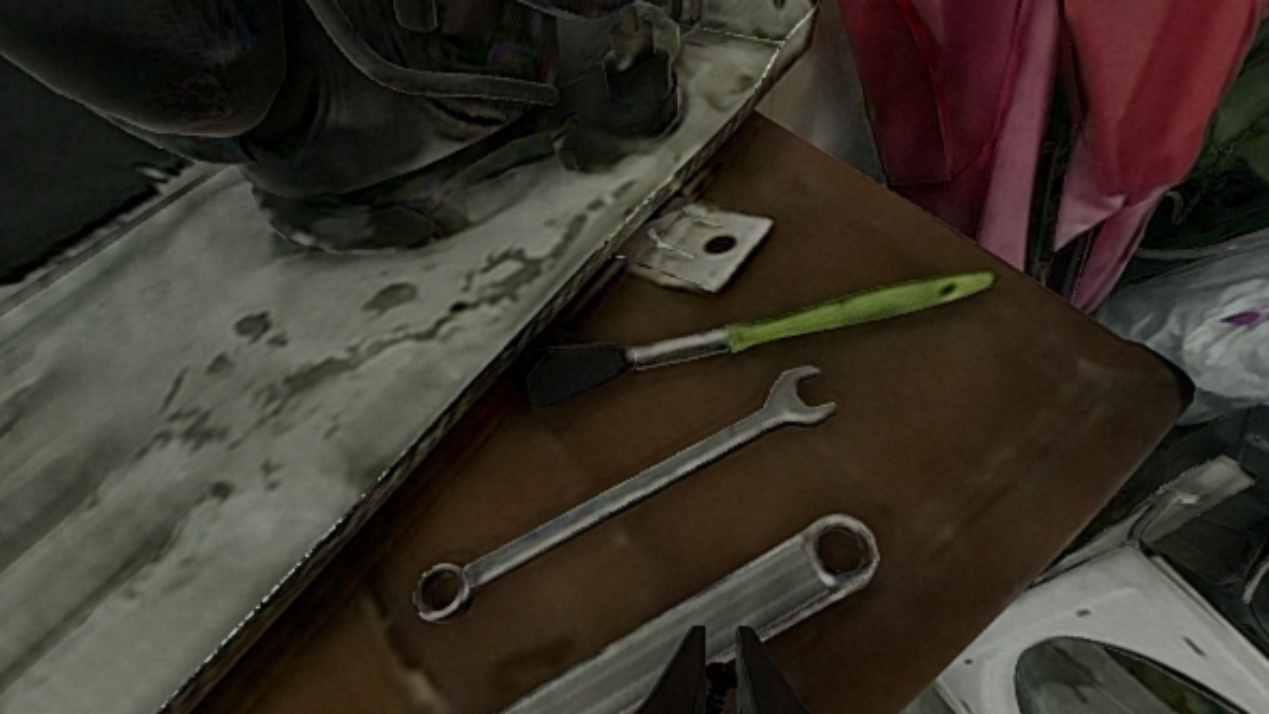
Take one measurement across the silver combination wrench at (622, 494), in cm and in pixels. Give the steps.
Physical size ≈ 13.0 cm
Endpoints: (415, 605), (801, 400)
Size in the image = √((801 - 415)² + (605 - 400)²) = 437 px
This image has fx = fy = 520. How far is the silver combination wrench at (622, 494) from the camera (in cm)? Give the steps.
Depth = focal length · physical size / size in the image = 520 · 13.0 / 437 = 15.5 cm
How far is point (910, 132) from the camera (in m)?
0.58
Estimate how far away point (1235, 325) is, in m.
0.80
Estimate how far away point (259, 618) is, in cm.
12.0
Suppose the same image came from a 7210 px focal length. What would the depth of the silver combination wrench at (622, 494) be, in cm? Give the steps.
Depth = focal length · physical size / size in the image = 7210 · 13.0 / 437 = 214.5 cm
